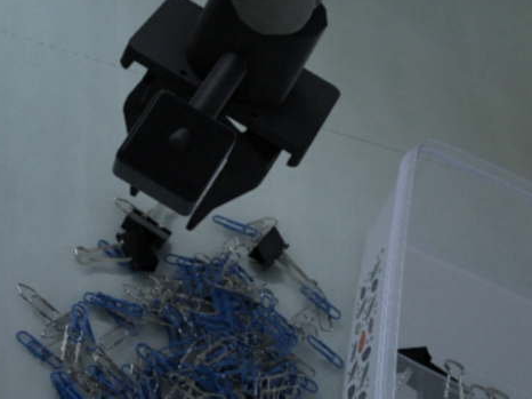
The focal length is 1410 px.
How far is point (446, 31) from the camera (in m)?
1.096
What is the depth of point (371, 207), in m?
0.888
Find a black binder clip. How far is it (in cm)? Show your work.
Location: (155, 236)
Edge pixels: (133, 210), (171, 234)
Span in the image = √((171 - 133)² + (234 - 210)²) = 45 px
Physical span ≈ 2.5 cm
Distance from the camera = focal length × physical span / span in the image = 1410 × 2.5 / 45 = 78.3 cm
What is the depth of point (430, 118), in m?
0.994
